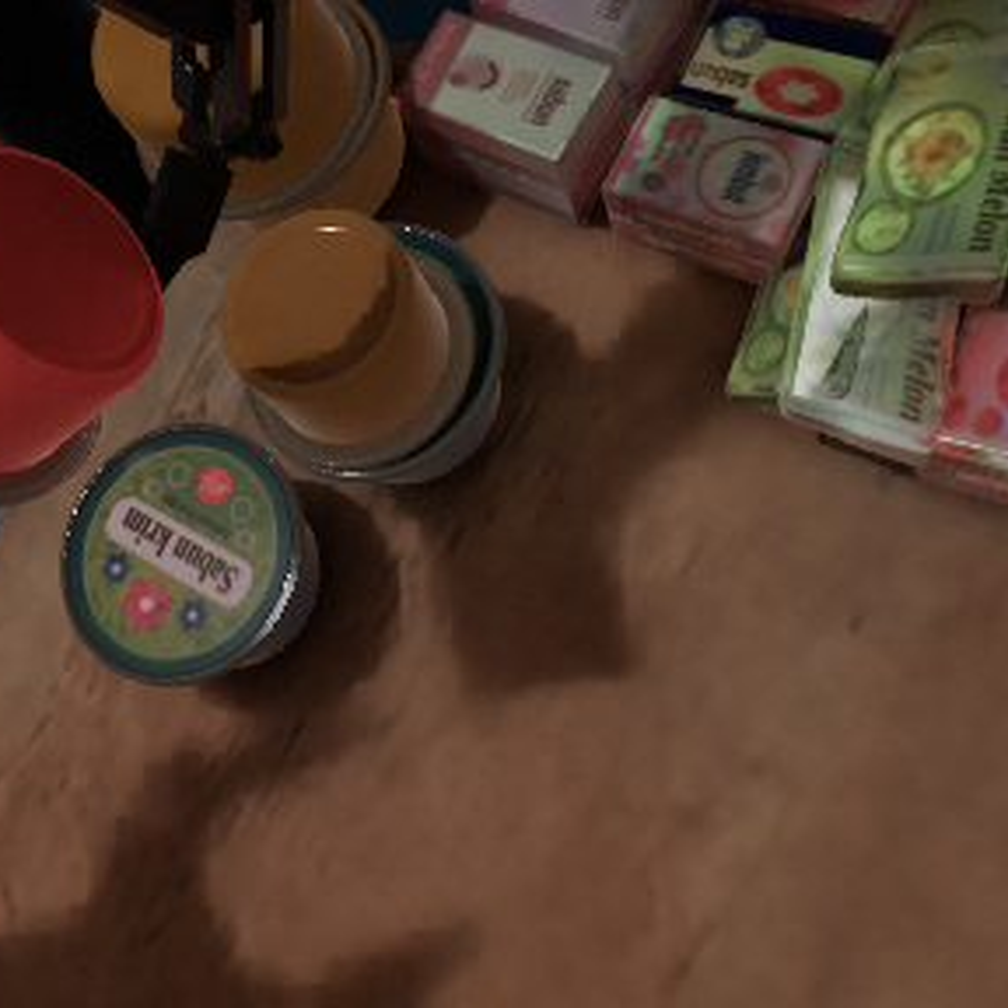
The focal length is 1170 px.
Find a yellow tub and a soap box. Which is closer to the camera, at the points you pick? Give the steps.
Yellow tub: at (376, 362), depth ≈ 42.0 cm
Soap box: at (530, 82), depth ≈ 49.5 cm
Comparison: 42.0 < 49.5
Closer: yellow tub
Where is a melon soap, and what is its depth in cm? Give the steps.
Pixel: (960, 180)
Edges: (908, 300), (991, 38)
Apparent size = √((991 - 908)² + (300 - 38)²) = 275 px
Actual size ≈ 9.6 cm
Depth = focal length × actual size / apparent size = 1170 × 9.6 / 275 = 40.8 cm
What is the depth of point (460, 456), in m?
0.51
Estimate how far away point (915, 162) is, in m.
0.42
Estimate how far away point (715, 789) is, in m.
0.46
